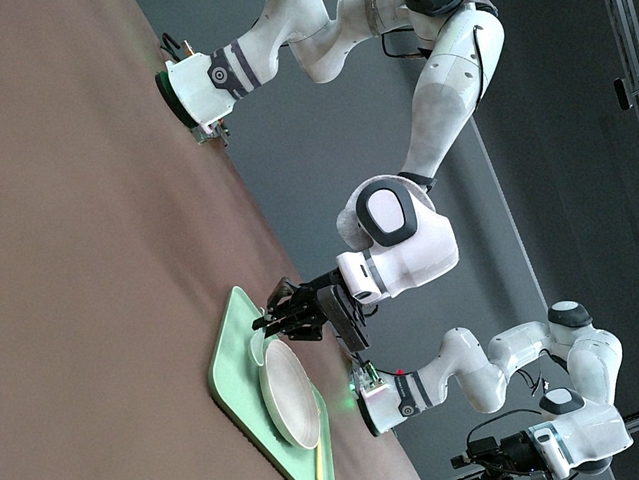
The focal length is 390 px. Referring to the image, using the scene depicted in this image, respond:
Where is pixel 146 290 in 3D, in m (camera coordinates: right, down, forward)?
(-0.223, 0.065, 0.505)

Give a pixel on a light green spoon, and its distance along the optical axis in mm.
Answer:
(254, 343), 642 mm

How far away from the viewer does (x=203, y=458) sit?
0.46 metres

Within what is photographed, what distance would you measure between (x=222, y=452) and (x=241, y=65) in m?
0.77

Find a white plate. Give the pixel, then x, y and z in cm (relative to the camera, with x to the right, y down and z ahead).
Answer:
[292,417], at (-4.9, 31.8, 70.1)

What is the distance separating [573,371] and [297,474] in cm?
80.2

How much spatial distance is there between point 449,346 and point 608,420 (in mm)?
452

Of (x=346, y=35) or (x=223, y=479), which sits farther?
(x=346, y=35)

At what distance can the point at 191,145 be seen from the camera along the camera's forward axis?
3.022 ft

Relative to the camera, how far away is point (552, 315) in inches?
46.56

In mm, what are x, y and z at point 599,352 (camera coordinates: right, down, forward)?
(717, 287, 1002)

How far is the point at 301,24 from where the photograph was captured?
85.2cm

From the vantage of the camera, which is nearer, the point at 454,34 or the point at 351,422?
the point at 454,34

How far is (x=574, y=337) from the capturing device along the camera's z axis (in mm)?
1131

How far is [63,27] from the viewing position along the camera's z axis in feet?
2.06

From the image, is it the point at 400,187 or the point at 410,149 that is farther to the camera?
the point at 410,149

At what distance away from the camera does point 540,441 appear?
0.76 metres

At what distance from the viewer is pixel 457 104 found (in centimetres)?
62.2

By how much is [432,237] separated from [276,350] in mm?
379
